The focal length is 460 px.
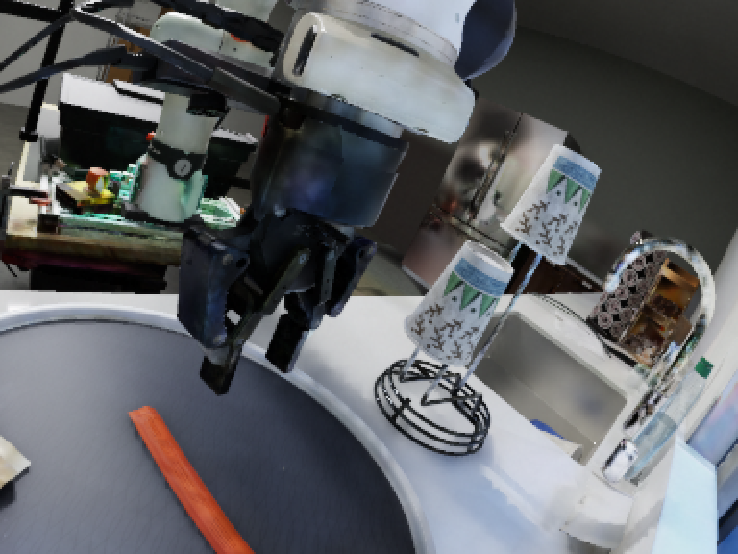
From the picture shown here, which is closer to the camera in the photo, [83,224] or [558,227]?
[558,227]

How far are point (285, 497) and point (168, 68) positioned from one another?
0.313m

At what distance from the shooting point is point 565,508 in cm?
50.1

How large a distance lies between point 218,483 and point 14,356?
0.682ft

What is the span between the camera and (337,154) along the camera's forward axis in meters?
0.202

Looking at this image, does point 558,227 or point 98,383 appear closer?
point 98,383

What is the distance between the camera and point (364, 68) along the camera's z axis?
142 mm

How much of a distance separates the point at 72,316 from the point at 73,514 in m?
0.226

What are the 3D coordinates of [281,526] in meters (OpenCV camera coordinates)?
(-0.061, 0.187, 0.303)

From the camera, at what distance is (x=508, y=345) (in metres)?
1.284

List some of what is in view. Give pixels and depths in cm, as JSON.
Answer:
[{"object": "green capped bottle", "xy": [646, 449], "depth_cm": 60.5}, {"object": "tap spout", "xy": [681, 362], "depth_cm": 74.2}, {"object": "wire holder", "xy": [454, 397], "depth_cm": 55.6}]

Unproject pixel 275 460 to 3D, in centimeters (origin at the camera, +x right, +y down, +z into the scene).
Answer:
(-7.6, 15.7, 36.3)

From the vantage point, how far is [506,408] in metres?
0.686

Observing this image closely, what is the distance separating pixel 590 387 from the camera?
1.116 meters

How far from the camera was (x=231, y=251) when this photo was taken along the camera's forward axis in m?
0.196

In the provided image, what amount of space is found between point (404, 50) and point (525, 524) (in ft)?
1.609

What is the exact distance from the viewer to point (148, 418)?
0.325 metres
